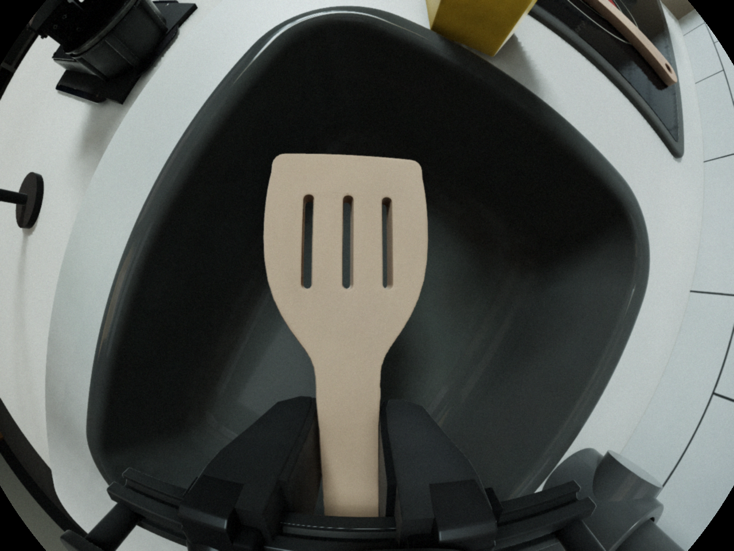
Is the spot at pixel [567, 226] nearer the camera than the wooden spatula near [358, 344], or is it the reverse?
wooden spatula near [358, 344]
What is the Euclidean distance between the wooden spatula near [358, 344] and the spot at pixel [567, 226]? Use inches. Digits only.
4.3
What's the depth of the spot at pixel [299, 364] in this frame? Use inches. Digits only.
5.4
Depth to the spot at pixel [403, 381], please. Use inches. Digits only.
5.5
